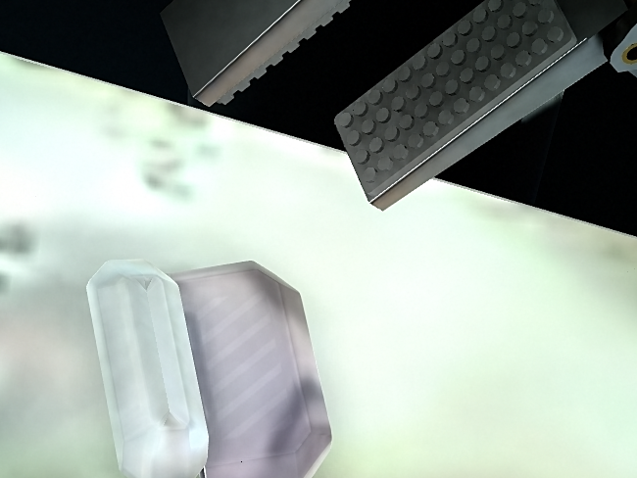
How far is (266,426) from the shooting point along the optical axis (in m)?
0.58

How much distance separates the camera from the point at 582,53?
496 mm

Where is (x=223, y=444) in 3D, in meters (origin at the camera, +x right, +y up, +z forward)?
(-0.022, -0.047, 0.574)

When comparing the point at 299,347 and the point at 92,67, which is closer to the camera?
the point at 299,347

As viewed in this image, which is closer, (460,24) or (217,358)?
(460,24)

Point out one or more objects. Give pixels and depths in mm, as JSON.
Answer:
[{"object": "case", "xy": [195, 409], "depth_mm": 566}]

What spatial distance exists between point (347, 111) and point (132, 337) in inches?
3.27

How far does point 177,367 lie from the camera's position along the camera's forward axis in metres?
0.57

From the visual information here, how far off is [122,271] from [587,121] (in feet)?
2.17

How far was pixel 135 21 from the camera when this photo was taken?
1.23m

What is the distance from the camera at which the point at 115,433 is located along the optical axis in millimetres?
566

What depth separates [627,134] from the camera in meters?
1.21

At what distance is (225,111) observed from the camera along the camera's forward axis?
0.97 m

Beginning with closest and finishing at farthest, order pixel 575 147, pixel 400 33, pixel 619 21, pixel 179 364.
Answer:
pixel 619 21, pixel 179 364, pixel 400 33, pixel 575 147

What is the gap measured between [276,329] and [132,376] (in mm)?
41

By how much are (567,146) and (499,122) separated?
70.7 centimetres

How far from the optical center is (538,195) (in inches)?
46.44

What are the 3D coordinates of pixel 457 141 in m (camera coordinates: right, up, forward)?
(0.028, 0.020, 0.505)
